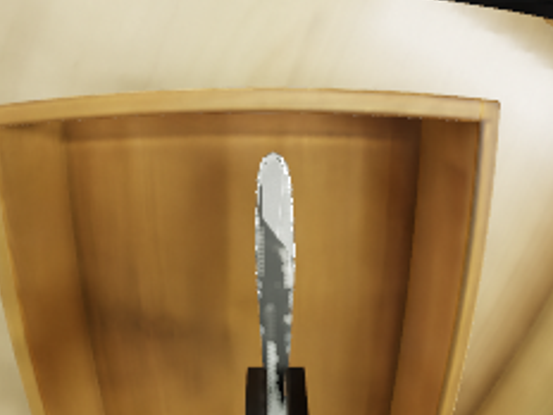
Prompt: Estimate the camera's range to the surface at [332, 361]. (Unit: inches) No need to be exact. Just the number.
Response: 8

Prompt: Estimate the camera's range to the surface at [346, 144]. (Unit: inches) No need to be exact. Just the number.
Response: 7

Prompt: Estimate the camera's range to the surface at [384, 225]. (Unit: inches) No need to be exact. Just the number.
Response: 8

